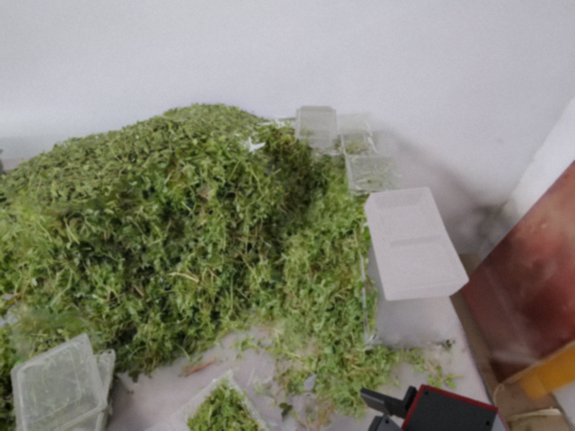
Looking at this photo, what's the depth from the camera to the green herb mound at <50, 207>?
About 25.5 in

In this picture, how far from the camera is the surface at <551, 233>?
About 46.4 in

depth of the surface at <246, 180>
About 30.6 in

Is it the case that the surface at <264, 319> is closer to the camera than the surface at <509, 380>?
Yes

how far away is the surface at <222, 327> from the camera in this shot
About 28.4 in

